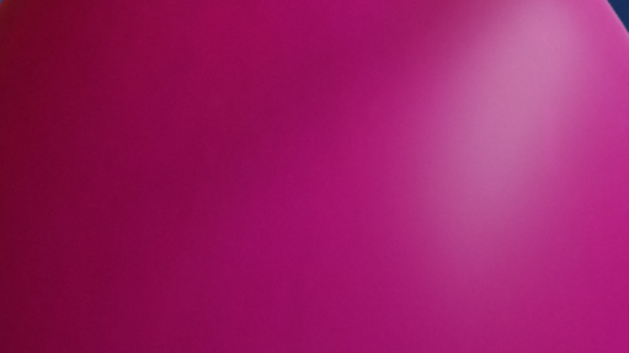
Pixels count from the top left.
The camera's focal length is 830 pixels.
The distance from the camera to the spot at column 575, row 70 comes out to 4.4 centimeters.
The spot at column 74, row 225 lies at roughly 3.9 centimeters from the camera.
From where the picture was taken, the spot at column 81, row 143 is about 4.1 centimeters away.
The photo places the spot at column 276, row 305 at a depth of 3.6 centimeters.
